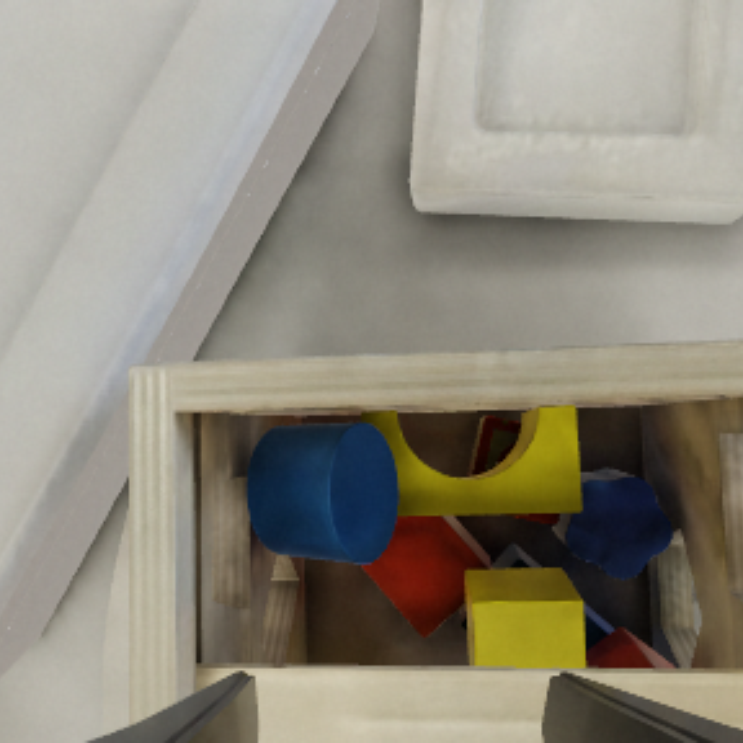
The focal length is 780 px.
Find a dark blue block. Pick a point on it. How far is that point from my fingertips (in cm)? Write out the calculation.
Where the fingertips would meet: pixel (401, 698), depth ≈ 10.7 cm
Dark blue block: pixel (610, 525), depth ≈ 23.3 cm
Ahead = object depth - fingertip depth = 23.3 - 10.7 = 12.6 cm
Right of the fingertips ≈ 7.1 cm
Down from the fingertips ≈ 0.1 cm
Distance = √(ahead² + right² + down²) = √(12.6² + 7.1² + 0.1²) = 14.5 cm
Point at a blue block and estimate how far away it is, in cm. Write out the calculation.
Pixel: (339, 468)
Edge pixels: (247, 494), (399, 494)
Size in the image = 399 - 247 = 152 px
True size ≈ 4.0 cm
Depth = focal length × true size / size in the image = 780 × 4.0 / 152 = 20.5 cm
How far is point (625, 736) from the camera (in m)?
0.078
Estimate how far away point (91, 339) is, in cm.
17.6
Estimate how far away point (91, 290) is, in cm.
17.7
